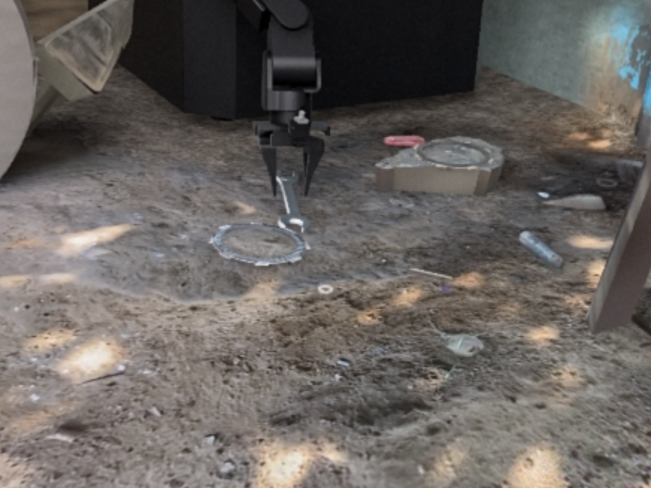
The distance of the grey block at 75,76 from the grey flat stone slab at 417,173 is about 0.50 meters.
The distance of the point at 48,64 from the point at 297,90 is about 0.34 meters.
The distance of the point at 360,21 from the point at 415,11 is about 0.11 meters.
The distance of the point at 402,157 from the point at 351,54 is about 0.28 meters.
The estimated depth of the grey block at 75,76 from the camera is 1.43 meters.
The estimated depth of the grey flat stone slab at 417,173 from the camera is 1.48 meters.
